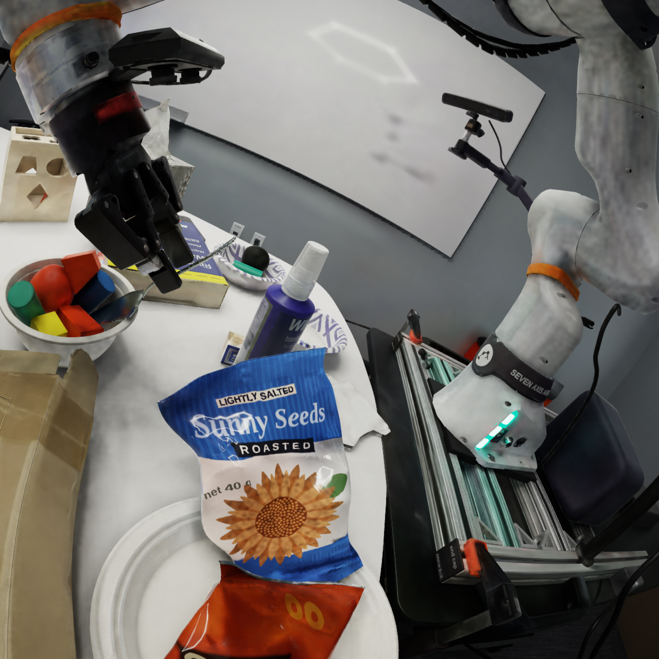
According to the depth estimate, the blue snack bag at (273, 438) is 0.235m from the camera.
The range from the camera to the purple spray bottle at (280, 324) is 0.308m.
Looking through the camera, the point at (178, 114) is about 1.586m away.
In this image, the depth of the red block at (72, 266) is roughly 0.280m.
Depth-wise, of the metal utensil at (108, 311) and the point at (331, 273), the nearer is the metal utensil at (108, 311).
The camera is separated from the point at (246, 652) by 0.120m.
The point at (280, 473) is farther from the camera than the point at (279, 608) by 0.073m.
